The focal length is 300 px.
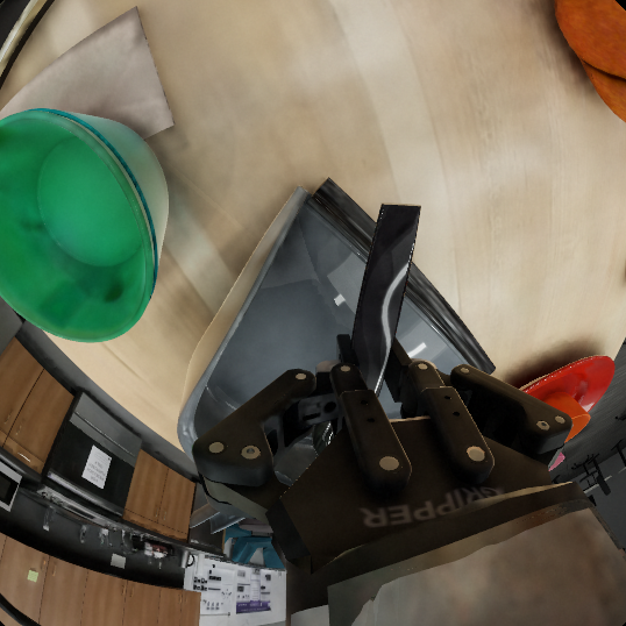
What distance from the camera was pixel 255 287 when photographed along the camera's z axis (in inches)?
5.51

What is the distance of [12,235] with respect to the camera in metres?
0.105

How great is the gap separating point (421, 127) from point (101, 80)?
16.2 cm

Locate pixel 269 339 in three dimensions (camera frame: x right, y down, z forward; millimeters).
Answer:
(-29, 18, 202)

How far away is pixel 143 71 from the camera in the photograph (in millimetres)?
95

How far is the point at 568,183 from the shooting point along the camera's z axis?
13.4 centimetres

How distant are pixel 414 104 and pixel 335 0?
63 millimetres

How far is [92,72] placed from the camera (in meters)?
0.088

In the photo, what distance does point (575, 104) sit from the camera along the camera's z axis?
0.328ft

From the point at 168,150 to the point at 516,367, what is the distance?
326mm

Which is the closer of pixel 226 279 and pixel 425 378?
pixel 425 378

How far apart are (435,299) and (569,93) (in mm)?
165

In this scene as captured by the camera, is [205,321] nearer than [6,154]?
No

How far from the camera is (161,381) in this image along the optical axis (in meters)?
0.239

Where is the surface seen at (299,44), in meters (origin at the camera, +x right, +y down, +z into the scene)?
(-0.005, -0.119, 0.097)

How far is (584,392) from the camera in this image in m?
0.282

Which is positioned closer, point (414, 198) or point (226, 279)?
point (414, 198)
